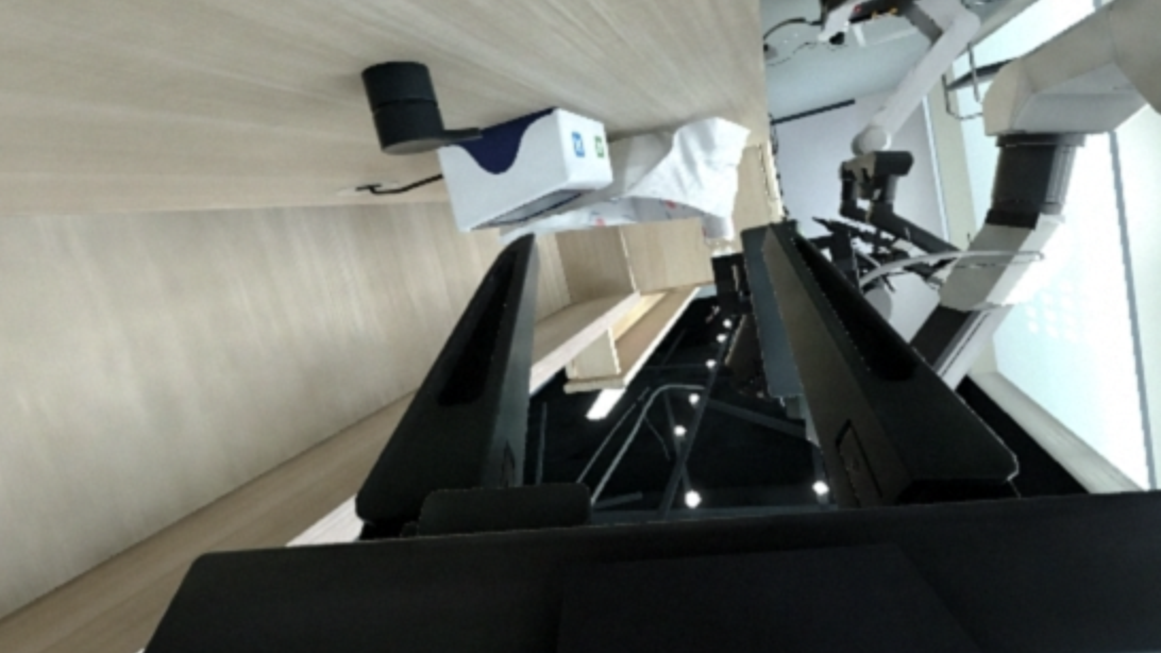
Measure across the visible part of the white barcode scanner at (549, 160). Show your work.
Actual span ≈ 13.4 cm
Endpoints: (448, 192), (605, 143)
Apparent span = √((605 - 448)² + (192 - 143)²) = 164 px
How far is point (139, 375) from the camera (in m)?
0.37
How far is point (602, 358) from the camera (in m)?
1.14
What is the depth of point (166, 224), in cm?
40.9
